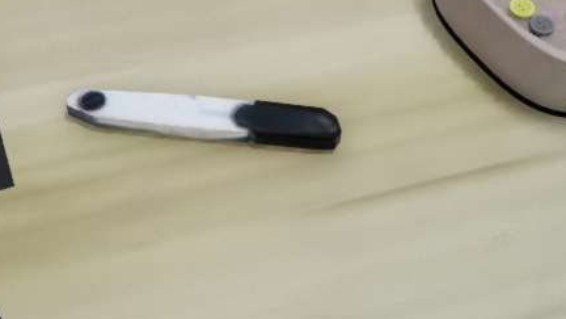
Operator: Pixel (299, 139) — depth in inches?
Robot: 15.8in
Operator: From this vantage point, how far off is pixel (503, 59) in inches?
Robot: 16.3in
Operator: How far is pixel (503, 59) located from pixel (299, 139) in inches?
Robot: 3.8in
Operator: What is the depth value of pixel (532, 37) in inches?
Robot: 15.6in
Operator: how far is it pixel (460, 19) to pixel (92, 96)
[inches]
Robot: 6.5in
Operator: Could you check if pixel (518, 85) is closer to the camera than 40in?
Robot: Yes
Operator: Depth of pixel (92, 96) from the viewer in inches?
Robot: 16.0in
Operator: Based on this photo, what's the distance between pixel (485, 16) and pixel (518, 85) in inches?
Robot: 1.4in
